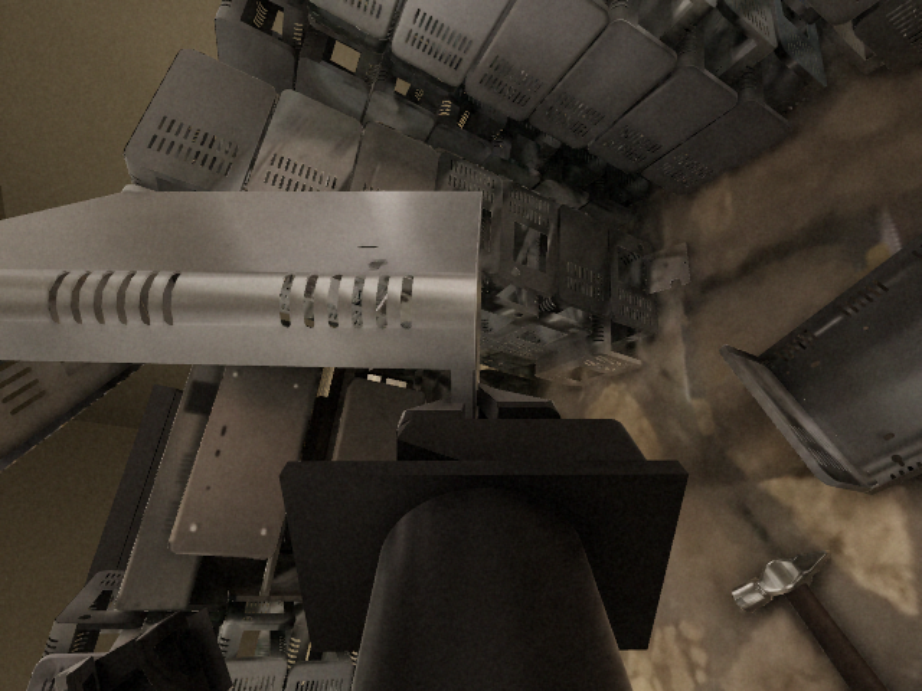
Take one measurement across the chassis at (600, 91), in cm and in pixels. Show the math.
Physical size: about 18.8 cm
Opposite edges: (566, 143), (644, 28)
Size in pixels = sqrt((644 - 566)^2 + (143 - 28)^2) = 139 px
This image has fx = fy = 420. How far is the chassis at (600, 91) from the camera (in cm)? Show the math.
Distance from the camera = focal length * physical size / size in pixels = 420 * 18.8 / 139 = 56.8 cm
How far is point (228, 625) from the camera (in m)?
0.68
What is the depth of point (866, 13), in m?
0.46
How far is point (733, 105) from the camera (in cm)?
57.5
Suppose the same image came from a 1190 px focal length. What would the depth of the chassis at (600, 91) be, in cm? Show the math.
Distance from the camera = focal length * physical size / size in pixels = 1190 * 18.8 / 139 = 160.9 cm
